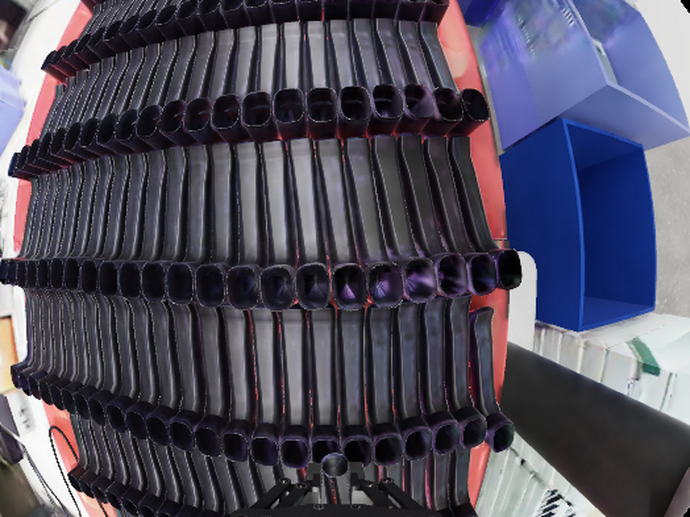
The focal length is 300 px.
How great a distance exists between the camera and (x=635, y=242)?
74.9 centimetres

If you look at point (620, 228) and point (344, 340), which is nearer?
point (344, 340)

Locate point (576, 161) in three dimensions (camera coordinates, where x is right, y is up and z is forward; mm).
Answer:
(945, 395, 925)

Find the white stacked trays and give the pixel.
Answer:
(597, 362)

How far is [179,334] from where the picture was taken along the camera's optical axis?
9.30 inches

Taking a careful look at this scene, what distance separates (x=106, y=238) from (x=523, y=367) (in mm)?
577

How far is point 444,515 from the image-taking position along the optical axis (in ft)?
0.74

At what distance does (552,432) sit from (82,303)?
0.56 metres

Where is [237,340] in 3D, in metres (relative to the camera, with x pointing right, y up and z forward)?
(-0.091, -0.070, 0.239)

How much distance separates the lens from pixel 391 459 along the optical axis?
0.22 metres

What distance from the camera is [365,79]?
0.798 ft

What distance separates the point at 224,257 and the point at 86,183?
195mm

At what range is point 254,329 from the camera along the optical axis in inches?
9.45

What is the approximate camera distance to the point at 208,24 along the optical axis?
219 millimetres

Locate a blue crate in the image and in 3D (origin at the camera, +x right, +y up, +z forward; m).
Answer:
[548,7], at (0.648, 0.782, 0.544)

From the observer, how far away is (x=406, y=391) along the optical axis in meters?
0.24

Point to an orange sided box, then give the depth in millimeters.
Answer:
(5, 346), 216 millimeters

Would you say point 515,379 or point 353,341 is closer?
point 353,341

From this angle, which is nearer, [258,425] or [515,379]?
[258,425]

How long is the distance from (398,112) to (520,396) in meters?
0.41
